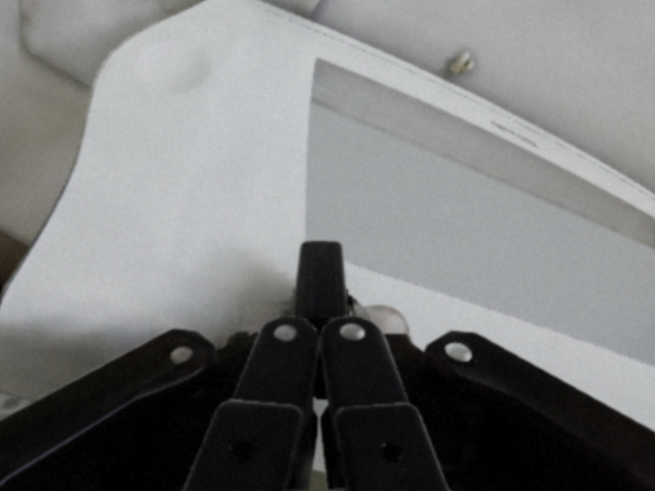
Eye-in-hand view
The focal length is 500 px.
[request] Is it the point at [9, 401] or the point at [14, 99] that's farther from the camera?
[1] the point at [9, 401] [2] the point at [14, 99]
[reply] 2
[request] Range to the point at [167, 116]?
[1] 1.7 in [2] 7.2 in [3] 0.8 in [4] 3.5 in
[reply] 2
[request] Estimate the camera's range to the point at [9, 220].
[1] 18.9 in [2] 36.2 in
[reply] 1
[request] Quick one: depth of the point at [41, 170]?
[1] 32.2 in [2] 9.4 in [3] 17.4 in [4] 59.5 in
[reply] 3
